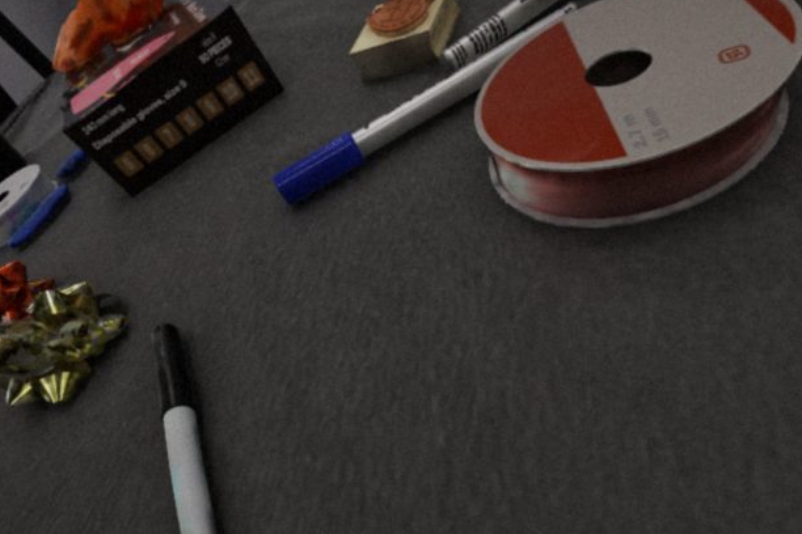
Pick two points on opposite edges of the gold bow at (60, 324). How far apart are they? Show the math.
Actual size ≈ 6.5 cm
Endpoints: (6, 395), (91, 285)
Size in pixels = √((91 − 6)² + (395 − 285)²) = 139 px
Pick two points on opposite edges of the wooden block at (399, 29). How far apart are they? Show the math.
Actual size ≈ 6.3 cm
Endpoints: (355, 41), (459, 14)
Size in pixels = √((459 − 355)² + (41 − 14)²) = 107 px
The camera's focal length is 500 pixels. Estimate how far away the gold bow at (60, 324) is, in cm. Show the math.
Distance = focal length × actual size / size in pixels = 500 × 6.5 / 139 = 23.4 cm
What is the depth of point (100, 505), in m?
0.191
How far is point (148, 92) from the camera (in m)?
0.314
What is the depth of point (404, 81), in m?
0.280
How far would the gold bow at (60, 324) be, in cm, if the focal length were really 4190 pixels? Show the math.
Distance = focal length × actual size / size in pixels = 4190 × 6.5 / 139 = 195.9 cm
